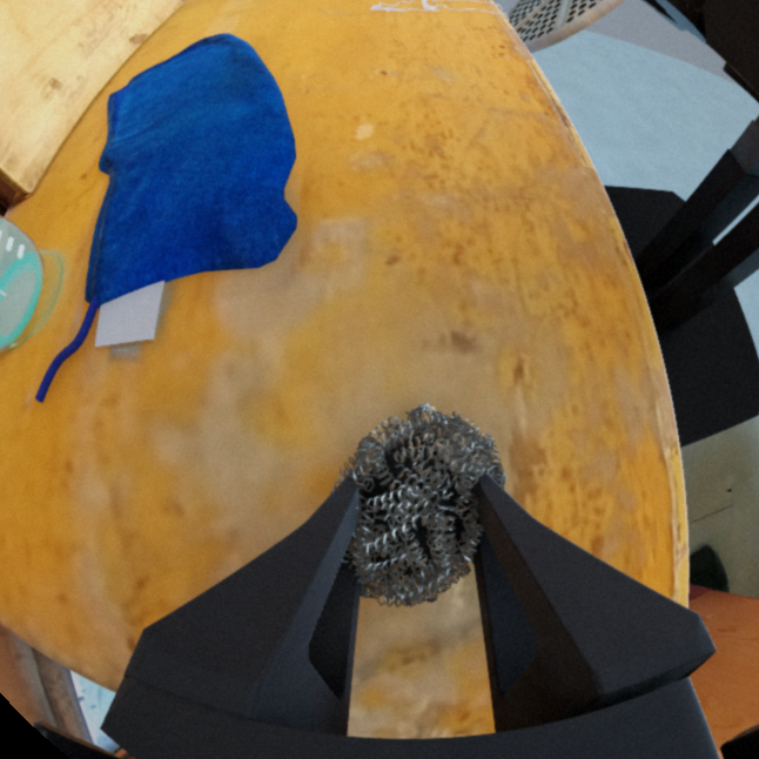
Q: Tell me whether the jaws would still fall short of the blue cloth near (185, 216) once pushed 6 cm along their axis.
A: yes
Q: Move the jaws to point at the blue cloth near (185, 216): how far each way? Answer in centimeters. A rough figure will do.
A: left: 11, then up: 7
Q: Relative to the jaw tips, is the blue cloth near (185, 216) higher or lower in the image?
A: higher
